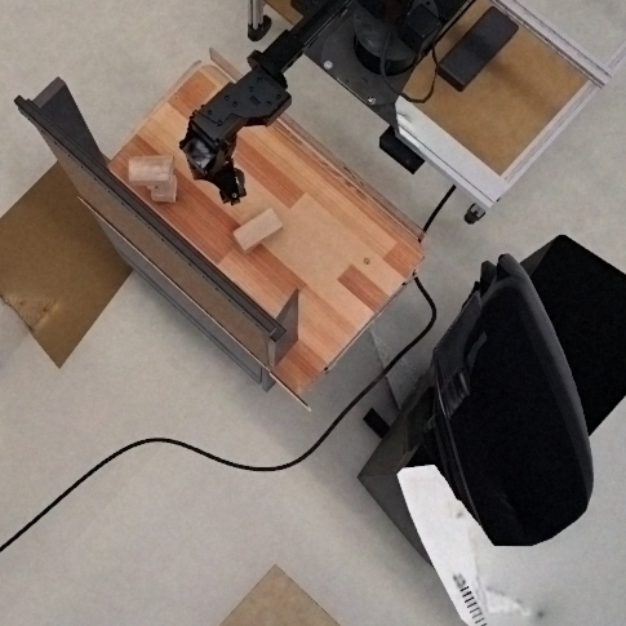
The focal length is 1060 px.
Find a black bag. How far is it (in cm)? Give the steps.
Pixel: (514, 412)
Edges: (451, 324), (538, 543)
Size in pixels = sqrt((538 - 451)^2 + (543 - 324)^2) = 236 px
True size: about 30.5 cm
Depth = focal length * true size / size in pixels = 1060 * 30.5 / 236 = 137.0 cm
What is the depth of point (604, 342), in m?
1.388
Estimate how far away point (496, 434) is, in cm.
126.8
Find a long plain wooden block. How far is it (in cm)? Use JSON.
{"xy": [260, 232], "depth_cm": 136.9}
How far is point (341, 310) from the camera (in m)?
1.373
